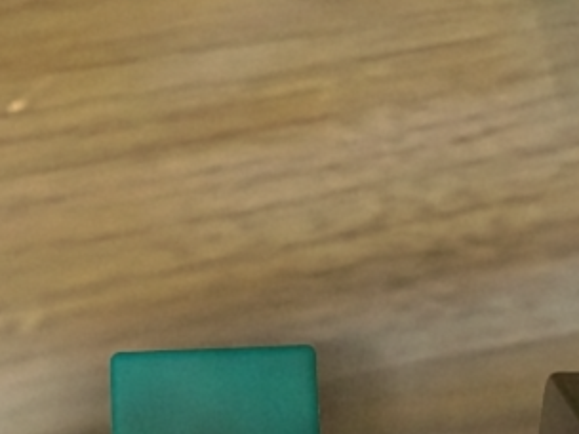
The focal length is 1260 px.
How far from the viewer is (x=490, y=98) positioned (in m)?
0.188

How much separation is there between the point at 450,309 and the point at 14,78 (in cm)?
7.2

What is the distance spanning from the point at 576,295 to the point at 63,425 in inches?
2.95

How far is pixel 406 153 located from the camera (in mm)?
185

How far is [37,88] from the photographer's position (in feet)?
0.608

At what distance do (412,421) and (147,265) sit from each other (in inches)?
1.71

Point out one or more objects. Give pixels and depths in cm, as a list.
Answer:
- small green cube (216, 427): 15.0 cm

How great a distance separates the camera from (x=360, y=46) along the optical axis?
0.189 metres

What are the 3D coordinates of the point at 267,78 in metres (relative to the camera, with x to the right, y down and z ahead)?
(-0.003, -0.020, 0.187)

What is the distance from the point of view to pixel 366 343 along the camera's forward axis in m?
0.179

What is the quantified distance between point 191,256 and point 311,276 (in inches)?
0.69

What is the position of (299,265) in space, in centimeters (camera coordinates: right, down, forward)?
(0.1, 0.7, 18.1)

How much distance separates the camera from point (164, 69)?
0.613ft

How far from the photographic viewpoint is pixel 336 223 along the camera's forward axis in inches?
7.19

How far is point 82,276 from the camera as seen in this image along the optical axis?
0.588ft
